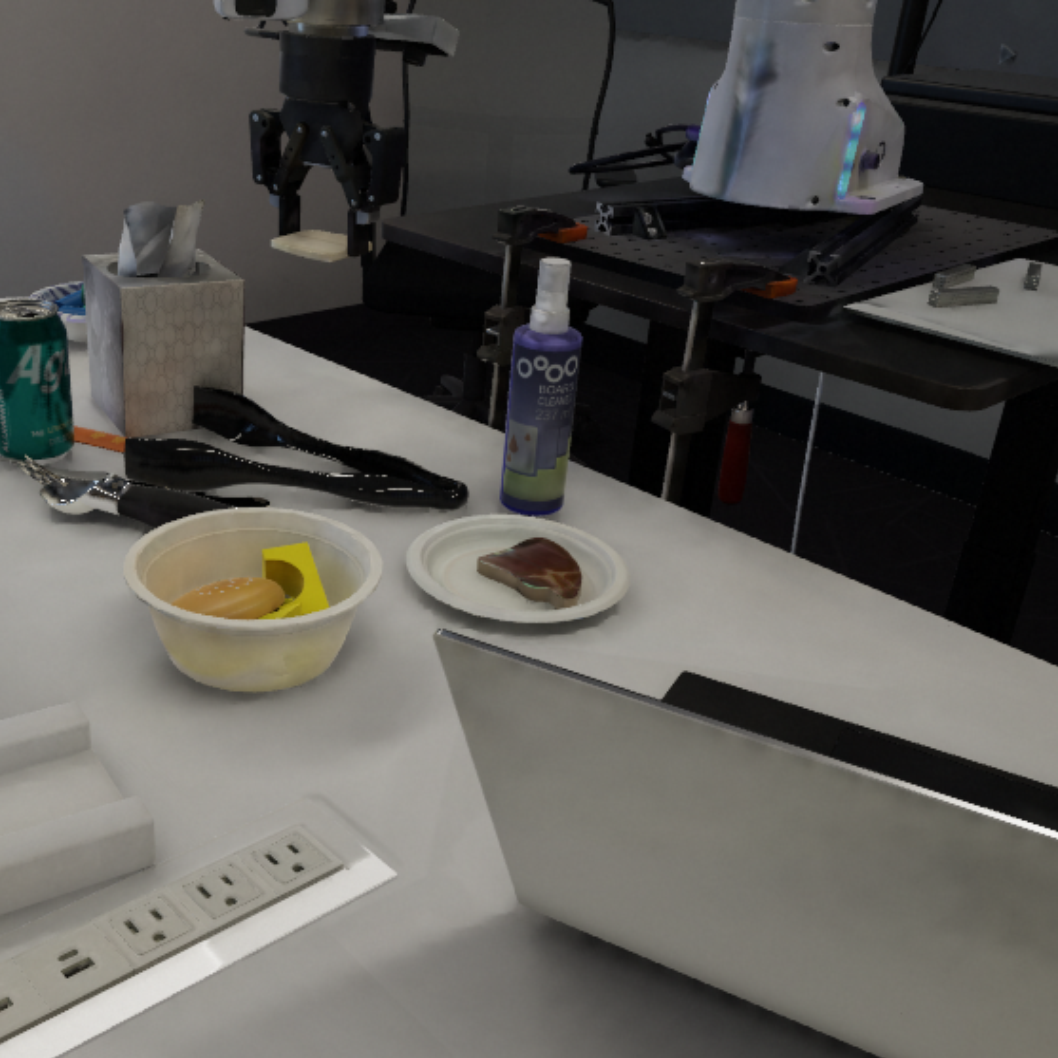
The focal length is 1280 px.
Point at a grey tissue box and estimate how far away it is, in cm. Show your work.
Pixel: (160, 283)
Endpoints: (158, 203), (173, 433)
Size in pixels = sqrt((173 - 158)**2 + (433 - 203)**2) = 230 px
Physical size ~ 19.1 cm
Depth = focal length * physical size / size in pixels = 1280 * 19.1 / 230 = 106.3 cm
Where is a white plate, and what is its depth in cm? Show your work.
Pixel: (447, 570)
Endpoints: (408, 568), (628, 568)
Size in pixels = 628 - 408 = 220 px
Physical size ~ 15.1 cm
Depth = focal length * physical size / size in pixels = 1280 * 15.1 / 220 = 87.9 cm
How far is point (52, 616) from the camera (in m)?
0.820
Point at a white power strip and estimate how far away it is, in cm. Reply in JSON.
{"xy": [6, 1001], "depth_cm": 53.0}
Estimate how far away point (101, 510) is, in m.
0.938
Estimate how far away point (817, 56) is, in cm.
101.8
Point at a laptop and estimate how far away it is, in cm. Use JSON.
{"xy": [981, 948], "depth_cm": 40.0}
